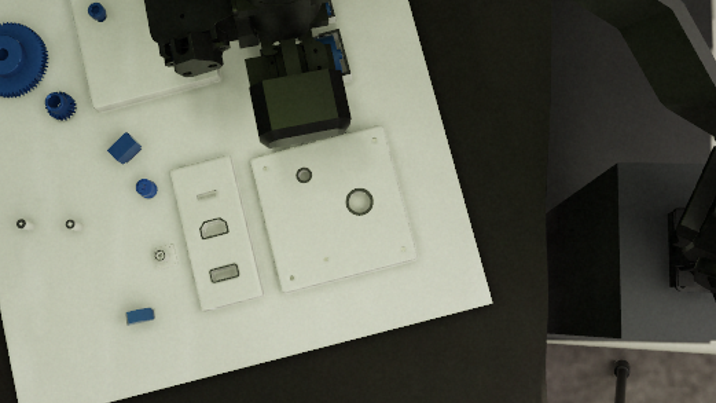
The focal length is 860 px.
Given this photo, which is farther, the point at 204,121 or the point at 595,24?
the point at 595,24

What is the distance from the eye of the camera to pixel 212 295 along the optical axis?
68.0 cm

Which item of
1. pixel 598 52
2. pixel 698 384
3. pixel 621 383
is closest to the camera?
pixel 598 52

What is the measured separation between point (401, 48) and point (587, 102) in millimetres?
649

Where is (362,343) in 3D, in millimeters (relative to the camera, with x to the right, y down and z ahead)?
(3, 112, 685)

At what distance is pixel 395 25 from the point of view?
28.10 inches

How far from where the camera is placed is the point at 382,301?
683mm

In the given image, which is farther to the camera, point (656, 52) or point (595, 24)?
point (595, 24)

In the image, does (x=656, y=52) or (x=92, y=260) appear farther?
(x=92, y=260)

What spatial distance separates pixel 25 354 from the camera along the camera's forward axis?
688 mm

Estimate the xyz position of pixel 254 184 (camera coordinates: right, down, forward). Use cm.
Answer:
(-8.4, -1.3, 70.0)

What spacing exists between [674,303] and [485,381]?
16.0cm

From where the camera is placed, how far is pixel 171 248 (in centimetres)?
69.4

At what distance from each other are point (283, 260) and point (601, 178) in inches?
11.29

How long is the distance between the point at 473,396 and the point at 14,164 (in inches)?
16.43

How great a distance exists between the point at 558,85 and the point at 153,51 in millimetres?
749

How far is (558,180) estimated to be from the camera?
1.27 m

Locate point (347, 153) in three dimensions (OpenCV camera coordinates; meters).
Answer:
(-0.009, -0.038, 0.691)

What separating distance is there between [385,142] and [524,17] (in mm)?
158

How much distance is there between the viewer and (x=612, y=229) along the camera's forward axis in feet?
2.34

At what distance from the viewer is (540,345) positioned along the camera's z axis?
0.68 m

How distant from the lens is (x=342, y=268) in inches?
26.72

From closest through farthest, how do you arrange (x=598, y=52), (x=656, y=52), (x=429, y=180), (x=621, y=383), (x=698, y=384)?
(x=656, y=52), (x=429, y=180), (x=598, y=52), (x=621, y=383), (x=698, y=384)
